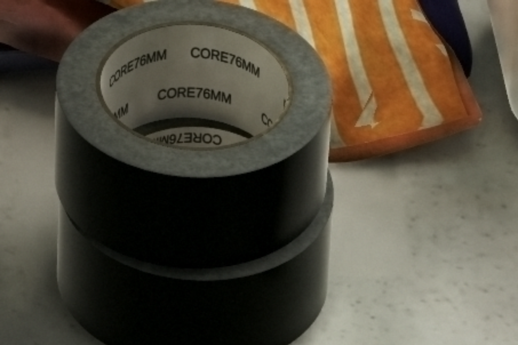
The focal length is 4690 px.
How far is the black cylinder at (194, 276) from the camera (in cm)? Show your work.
Real size ≈ 11.2 cm
Edges: (60, 293), (329, 260)
Size in the image = √((329 - 60)² + (293 - 260)²) = 271 px
Depth = focal length × real size / size in the image = 4690 × 11.2 / 271 = 193.8 cm
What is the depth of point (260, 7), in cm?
201.9
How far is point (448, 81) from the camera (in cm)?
203.8
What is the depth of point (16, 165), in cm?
200.5
